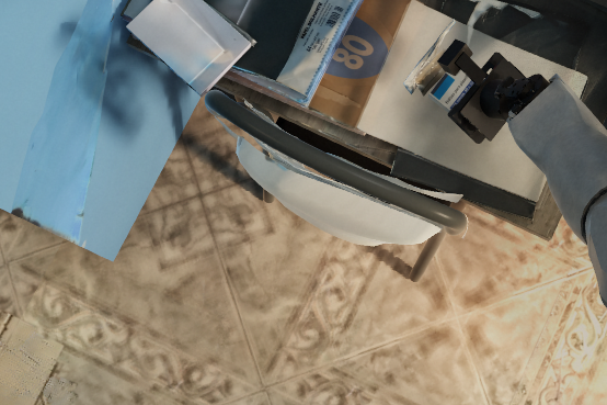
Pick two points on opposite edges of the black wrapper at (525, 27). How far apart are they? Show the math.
Physical size ≈ 23.1 cm
Endpoints: (443, 0), (581, 46)
Size in pixels = sqrt((581 - 443)^2 + (46 - 0)^2) = 145 px
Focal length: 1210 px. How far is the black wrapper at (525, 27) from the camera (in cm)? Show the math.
Depth = focal length * physical size / size in pixels = 1210 * 23.1 / 145 = 192.8 cm
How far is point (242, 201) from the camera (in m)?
2.615
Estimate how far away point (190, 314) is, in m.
2.565
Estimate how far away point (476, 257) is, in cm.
261.4
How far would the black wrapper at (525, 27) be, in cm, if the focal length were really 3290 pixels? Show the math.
Depth = focal length * physical size / size in pixels = 3290 * 23.1 / 145 = 524.1 cm
